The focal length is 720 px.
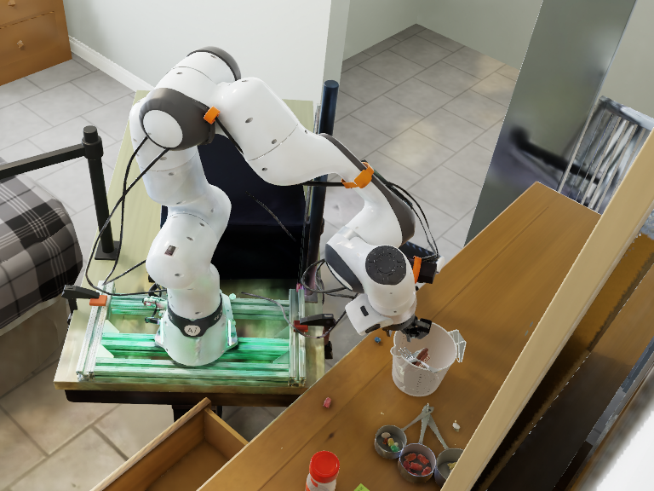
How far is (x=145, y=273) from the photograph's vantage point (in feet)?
6.100

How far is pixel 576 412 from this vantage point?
1547 millimetres

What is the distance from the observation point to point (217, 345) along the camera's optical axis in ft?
5.263

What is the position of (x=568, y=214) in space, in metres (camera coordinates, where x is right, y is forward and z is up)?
(0.689, 2.045, 0.089)

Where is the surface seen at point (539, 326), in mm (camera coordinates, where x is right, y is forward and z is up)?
(150, 506, -57)

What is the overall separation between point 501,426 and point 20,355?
2163mm

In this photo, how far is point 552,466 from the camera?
1444 millimetres

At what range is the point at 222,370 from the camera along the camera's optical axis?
5.300 feet

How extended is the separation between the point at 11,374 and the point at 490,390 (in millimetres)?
1654

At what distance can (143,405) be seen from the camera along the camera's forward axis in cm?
247.5

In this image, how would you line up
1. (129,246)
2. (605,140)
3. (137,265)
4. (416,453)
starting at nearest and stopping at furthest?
1. (416,453)
2. (137,265)
3. (129,246)
4. (605,140)

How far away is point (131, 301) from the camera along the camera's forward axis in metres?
1.736

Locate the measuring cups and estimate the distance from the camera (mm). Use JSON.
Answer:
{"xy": [444, 459], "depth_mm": 1419}

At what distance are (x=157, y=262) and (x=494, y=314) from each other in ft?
2.757

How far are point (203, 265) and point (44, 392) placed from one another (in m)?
1.409

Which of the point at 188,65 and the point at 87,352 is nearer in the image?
the point at 188,65

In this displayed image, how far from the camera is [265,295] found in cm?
184.4

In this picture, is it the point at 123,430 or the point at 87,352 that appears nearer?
the point at 87,352
